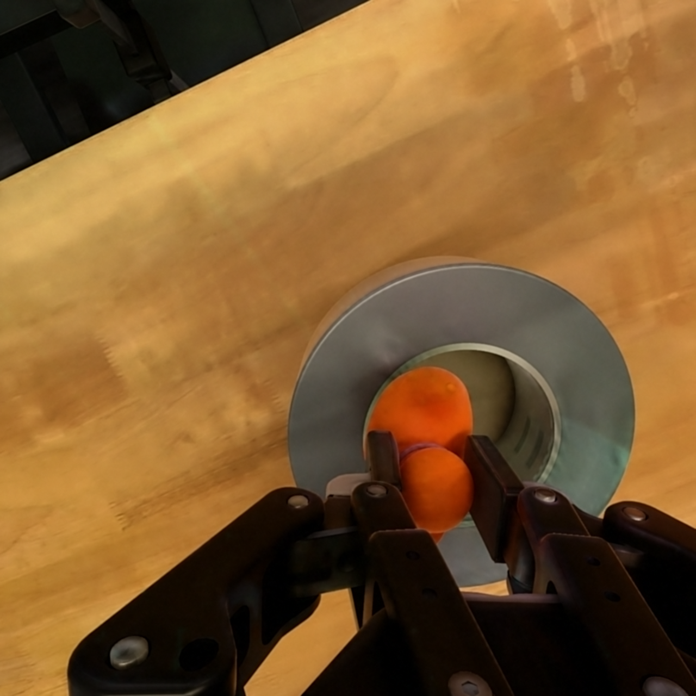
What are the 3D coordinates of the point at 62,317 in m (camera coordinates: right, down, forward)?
(-0.172, -0.018, 0.307)

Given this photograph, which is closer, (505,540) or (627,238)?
(505,540)

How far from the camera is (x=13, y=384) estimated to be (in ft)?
1.036

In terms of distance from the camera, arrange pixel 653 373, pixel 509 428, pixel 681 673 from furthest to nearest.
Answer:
pixel 653 373, pixel 509 428, pixel 681 673

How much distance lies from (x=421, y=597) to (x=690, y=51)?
33.3cm

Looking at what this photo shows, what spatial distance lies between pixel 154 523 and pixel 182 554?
0.095ft

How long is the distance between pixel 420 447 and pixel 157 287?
0.685 feet

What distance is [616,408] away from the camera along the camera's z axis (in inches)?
8.01

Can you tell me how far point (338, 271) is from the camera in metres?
0.303

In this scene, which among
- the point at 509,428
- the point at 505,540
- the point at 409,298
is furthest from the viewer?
the point at 509,428

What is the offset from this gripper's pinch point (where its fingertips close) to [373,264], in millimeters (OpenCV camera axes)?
(-10, -86, 136)

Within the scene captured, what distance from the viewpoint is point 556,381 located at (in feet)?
0.657

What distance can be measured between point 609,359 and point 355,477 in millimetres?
121

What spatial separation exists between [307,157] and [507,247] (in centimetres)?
12.7

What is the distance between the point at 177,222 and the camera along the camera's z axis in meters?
0.295

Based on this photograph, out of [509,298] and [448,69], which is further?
[448,69]

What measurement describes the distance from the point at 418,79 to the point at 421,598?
10.80 inches

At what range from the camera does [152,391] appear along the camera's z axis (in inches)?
12.54

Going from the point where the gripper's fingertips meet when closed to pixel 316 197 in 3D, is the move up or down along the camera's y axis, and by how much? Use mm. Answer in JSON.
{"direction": "up", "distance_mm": 123}

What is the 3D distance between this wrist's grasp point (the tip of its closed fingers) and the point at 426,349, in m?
0.047

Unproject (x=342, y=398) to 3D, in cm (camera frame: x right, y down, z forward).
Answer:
(-0.2, 2.0, 20.0)

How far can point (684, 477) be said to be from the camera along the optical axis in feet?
1.114

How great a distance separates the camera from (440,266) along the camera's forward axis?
189mm

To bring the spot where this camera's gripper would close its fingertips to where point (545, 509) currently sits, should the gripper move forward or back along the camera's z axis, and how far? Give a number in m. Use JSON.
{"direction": "back", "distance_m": 0.051}

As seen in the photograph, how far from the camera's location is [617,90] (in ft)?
0.927

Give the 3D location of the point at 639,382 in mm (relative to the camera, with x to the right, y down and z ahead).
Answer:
(185, 22, 323)
